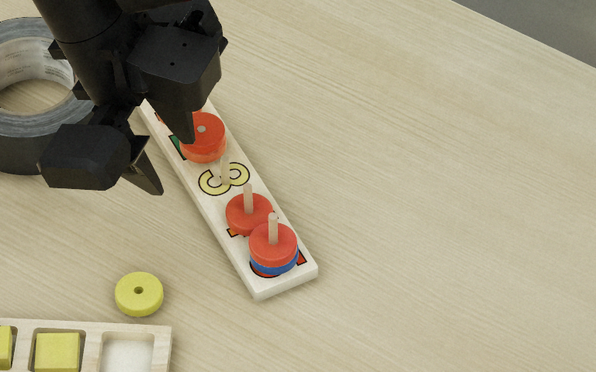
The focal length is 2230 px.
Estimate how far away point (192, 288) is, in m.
1.694
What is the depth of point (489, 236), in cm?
172.5
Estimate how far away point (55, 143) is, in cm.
160.7
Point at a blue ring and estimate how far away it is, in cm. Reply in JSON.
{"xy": [280, 270], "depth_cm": 168.1}
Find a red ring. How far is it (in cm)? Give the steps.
Pixel: (267, 250)
Edges: (248, 244), (297, 244)
Apparent span = 297 - 248 = 49 px
Actual span ~ 3.7 cm
Depth = focal length * actual span / apparent span = 2230 * 3.7 / 49 = 168.4 cm
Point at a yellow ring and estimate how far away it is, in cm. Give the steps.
Pixel: (137, 297)
Edges: (114, 294), (162, 294)
Apparent span = 162 - 114 = 48 px
Actual span ~ 3.6 cm
Depth = focal length * actual span / apparent span = 2230 * 3.6 / 48 = 167.2 cm
